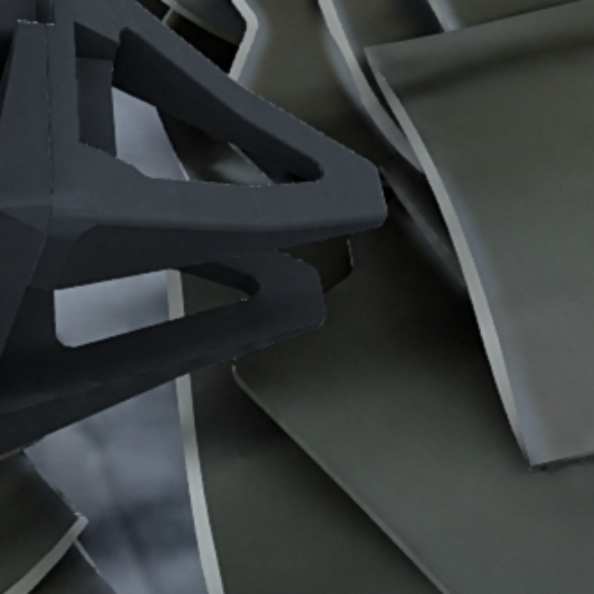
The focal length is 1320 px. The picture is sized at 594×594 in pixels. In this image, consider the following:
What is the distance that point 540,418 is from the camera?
294 mm

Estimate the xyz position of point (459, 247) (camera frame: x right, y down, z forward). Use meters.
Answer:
(0.037, -0.012, 0.305)

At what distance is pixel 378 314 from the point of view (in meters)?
0.32

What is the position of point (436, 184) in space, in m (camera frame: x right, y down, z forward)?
(0.033, -0.027, 0.313)

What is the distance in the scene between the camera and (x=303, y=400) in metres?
0.30

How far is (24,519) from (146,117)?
15.6 centimetres

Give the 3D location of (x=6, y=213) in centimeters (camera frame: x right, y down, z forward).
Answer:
(-4.6, -1.3, 20.6)

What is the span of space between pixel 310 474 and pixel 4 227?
0.12 m

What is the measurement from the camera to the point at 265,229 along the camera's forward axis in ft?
0.80

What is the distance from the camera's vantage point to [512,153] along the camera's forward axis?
31.9 cm

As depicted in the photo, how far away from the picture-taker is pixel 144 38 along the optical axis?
248mm

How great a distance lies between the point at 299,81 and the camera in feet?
1.16

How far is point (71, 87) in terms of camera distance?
0.23 metres

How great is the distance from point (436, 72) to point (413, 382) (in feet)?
0.28

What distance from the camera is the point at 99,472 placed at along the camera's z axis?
34.7 cm
